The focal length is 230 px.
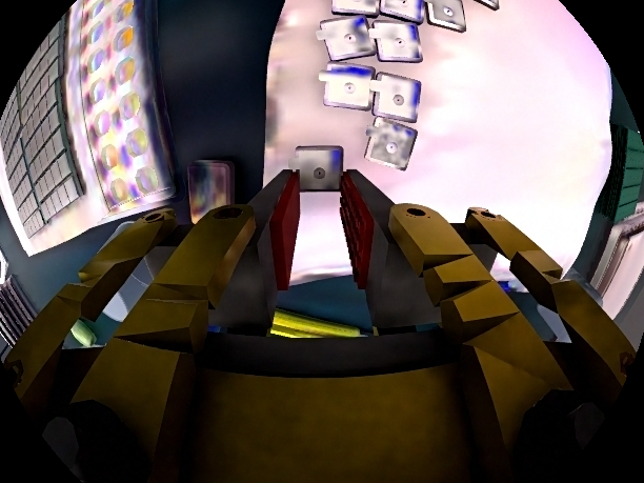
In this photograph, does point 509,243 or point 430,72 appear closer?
point 509,243

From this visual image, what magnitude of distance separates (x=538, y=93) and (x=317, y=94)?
13.9cm

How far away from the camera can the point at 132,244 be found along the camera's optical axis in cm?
3.5

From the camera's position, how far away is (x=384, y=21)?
2.65 inches

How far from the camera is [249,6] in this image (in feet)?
0.282

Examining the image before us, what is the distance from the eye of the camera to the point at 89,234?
6.26 inches

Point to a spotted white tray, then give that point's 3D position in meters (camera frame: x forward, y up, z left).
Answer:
[138, 122], at (0.111, 0.082, 0.127)

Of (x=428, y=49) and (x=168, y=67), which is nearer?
(x=428, y=49)

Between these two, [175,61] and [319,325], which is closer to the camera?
[175,61]

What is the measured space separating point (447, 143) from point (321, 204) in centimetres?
7.3

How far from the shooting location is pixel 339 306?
0.198m

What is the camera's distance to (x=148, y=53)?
0.288ft

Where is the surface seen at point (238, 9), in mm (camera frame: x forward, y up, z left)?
(86, 143, 51)

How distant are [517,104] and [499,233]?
117mm

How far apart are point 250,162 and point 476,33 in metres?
0.156

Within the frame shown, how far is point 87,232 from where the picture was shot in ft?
0.517

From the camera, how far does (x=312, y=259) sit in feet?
0.432

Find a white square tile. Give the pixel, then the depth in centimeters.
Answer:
(356, 91), 8.5 centimeters

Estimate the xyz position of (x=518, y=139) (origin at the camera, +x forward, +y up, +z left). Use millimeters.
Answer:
(95, 60, -117)
